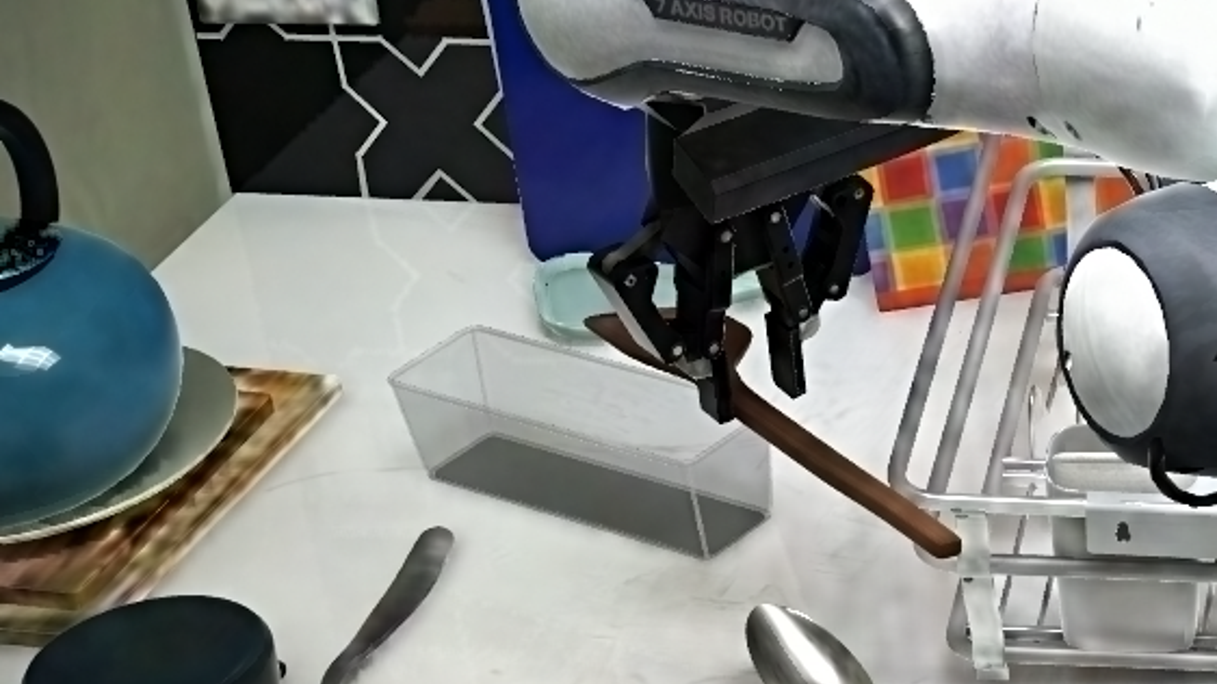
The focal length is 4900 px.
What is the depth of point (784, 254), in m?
2.231
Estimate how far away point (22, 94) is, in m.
2.788
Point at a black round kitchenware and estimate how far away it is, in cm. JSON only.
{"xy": [215, 672], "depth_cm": 240.6}
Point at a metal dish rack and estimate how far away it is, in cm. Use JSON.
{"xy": [975, 624], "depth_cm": 230.1}
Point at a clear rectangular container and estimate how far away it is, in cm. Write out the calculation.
Pixel: (626, 472)
Edge pixels: (558, 516), (605, 359)
Size in the image = √((605 - 558)² + (516 - 359)²) = 164 px
Real size ≈ 8.7 cm
Depth = focal length × real size / size in the image = 4900 × 8.7 / 164 = 259.9 cm
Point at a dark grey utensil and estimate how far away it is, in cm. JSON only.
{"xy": [419, 568], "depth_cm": 251.4}
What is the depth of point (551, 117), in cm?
279.1
